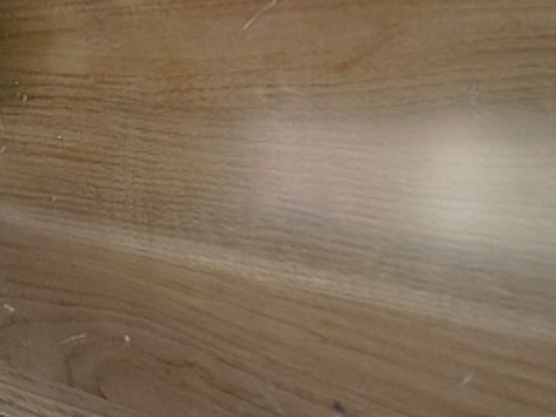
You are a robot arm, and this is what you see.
Please determine whether point column 489, row 223 is closer to the camera than point column 87, row 239. yes
What's farther from the viewpoint: point column 160, row 359 or point column 340, row 206? point column 160, row 359
Report the point-to-point distance between point column 466, row 59 and point column 489, row 223. I need it in millimeters. Digits only. 57
what's the real distance point column 112, row 256 to point column 160, row 359
I need it in millimeters. Digits only. 55
Camera-to-point column 466, row 59 range? I need it in millimeters. Digits only. 343
